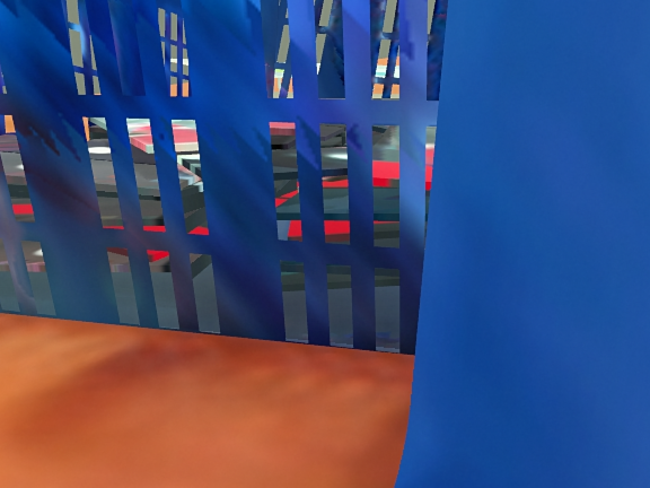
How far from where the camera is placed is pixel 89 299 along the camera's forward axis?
0.397ft

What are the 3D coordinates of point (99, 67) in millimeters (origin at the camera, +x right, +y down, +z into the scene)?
(-33, -26, 103)

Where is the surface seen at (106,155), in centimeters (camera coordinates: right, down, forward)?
(-4.7, -1.9, 15.1)

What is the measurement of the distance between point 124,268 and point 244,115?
0.146 ft

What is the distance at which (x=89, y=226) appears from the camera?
115mm

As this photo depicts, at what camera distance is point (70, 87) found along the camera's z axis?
4.16 inches

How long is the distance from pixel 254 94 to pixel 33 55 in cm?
3.5

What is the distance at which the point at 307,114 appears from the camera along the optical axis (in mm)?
97

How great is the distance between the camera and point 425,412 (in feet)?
0.176

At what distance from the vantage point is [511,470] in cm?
5.1

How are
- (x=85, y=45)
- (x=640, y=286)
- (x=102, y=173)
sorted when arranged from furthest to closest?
1. (x=85, y=45)
2. (x=102, y=173)
3. (x=640, y=286)

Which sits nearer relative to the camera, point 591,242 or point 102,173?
point 591,242

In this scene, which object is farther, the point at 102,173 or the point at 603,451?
the point at 102,173

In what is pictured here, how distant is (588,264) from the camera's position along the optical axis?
0.045 meters

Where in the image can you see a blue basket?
[78,272]

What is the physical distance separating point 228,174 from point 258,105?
0.039ft

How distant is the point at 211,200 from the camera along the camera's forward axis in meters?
0.107

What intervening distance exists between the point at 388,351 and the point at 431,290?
0.196 ft
